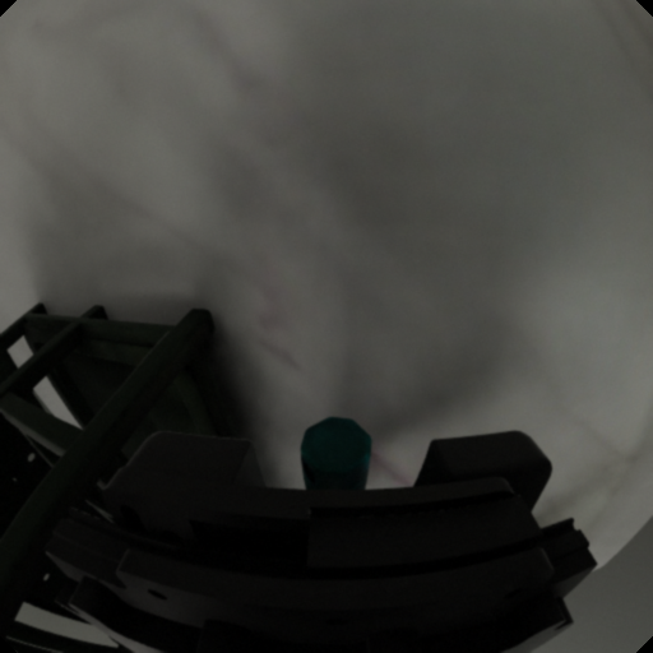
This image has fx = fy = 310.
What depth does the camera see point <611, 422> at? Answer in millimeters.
122 millimetres

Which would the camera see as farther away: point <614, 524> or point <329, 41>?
Point <614, 524>

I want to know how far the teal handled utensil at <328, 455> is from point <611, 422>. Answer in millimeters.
172 millimetres

